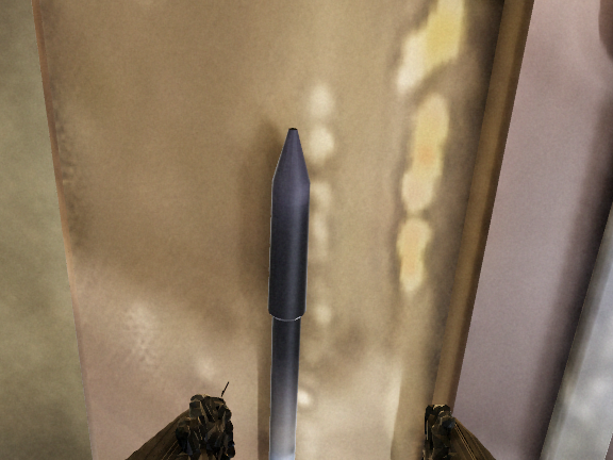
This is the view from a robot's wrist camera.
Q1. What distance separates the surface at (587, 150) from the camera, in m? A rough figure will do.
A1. approximately 0.13 meters

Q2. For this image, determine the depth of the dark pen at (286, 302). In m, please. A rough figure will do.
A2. approximately 0.15 meters

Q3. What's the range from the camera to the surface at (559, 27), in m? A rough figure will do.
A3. approximately 0.12 meters

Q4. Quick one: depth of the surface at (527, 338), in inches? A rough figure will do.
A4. approximately 6 inches

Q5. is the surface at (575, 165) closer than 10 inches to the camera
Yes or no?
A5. yes

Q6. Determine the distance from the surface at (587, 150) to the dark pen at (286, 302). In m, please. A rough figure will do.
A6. approximately 0.08 meters

